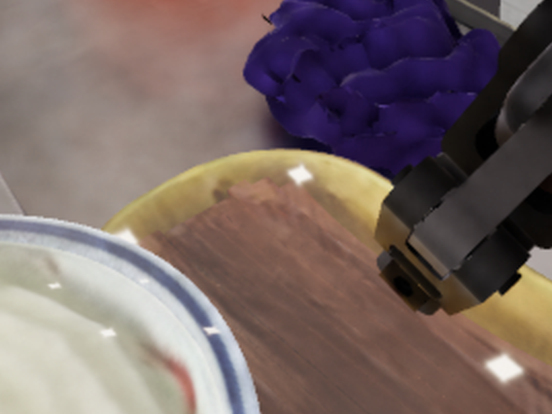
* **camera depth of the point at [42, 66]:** 53.5cm
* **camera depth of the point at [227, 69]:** 50.9cm
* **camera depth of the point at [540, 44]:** 16.8cm
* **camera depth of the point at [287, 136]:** 45.1cm
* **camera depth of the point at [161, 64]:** 52.1cm
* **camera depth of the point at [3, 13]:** 59.8cm
